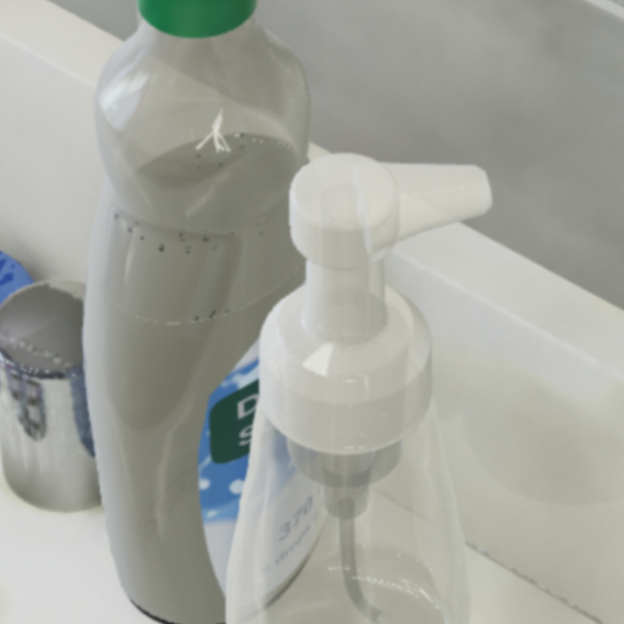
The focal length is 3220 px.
Would the clear soap dispenser at [330, 535] be more than 340 mm from the camera in this shot? (yes/no)
Yes
Between the spot at pixel [170, 31] and the spot at pixel [38, 21], what's closest to the camera?
spot at pixel [170, 31]
what depth is the spot at pixel [230, 521] at
Give it in millimetres. Digits only.
854
please estimate depth for the spot at pixel [171, 15]
Give it in millimetres. Digits only.
755
